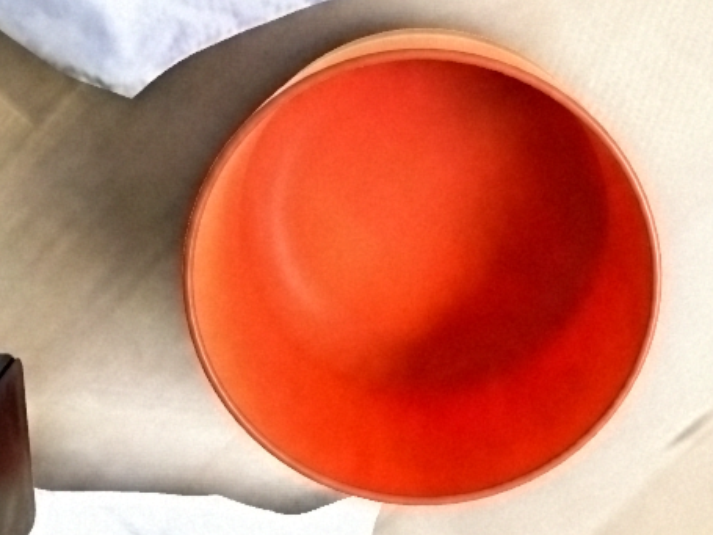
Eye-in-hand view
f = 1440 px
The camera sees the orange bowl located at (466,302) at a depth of 11 inches.
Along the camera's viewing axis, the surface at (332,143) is 10 inches out.
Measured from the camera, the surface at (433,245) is 10 inches away.
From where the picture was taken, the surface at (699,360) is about 11 inches away.
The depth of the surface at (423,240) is 10 inches.
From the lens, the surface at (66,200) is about 11 inches away.
